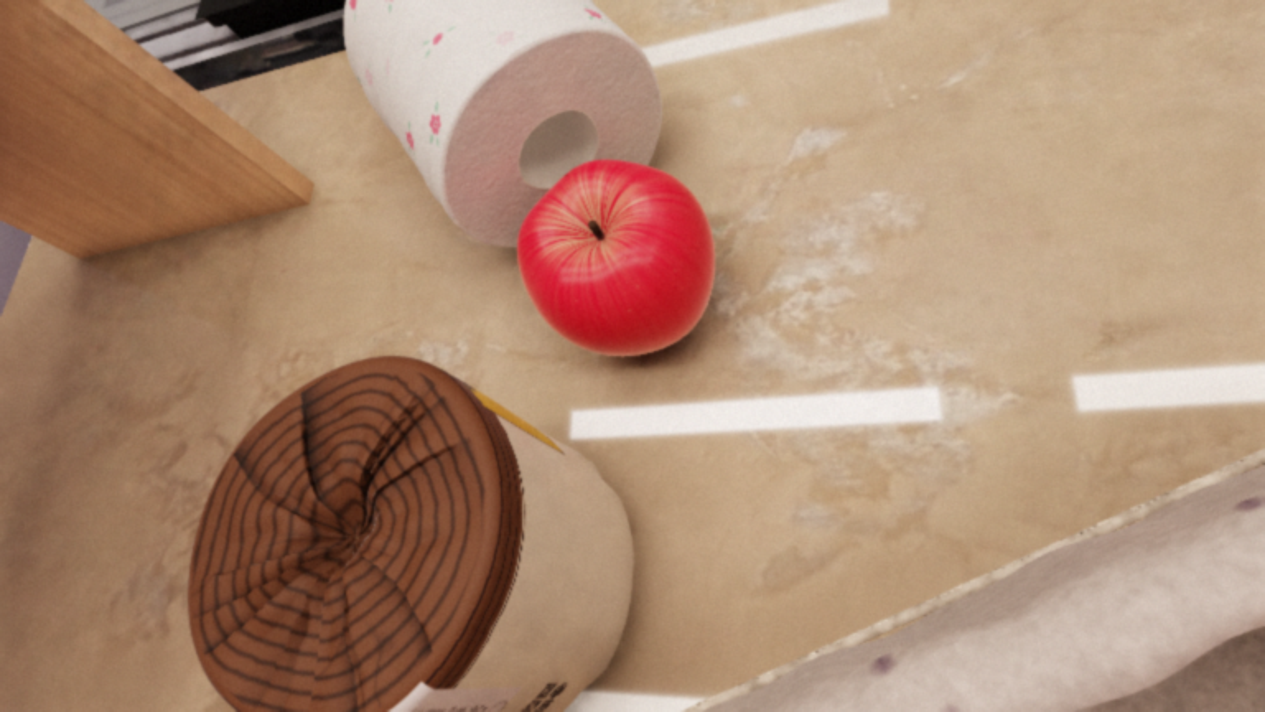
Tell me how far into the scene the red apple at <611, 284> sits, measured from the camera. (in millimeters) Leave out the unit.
277
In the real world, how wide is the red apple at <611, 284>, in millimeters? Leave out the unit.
77
